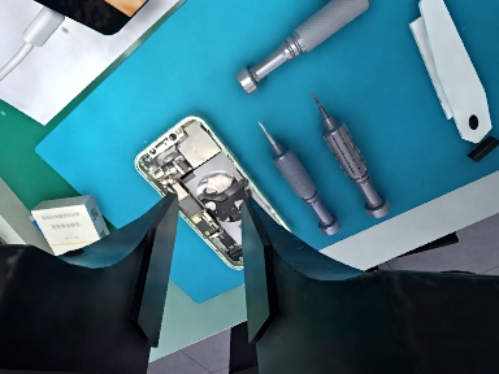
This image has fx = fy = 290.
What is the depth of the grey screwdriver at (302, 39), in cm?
16.7
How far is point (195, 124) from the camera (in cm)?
21.3
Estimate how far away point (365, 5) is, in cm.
16.2
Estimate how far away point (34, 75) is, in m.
0.208
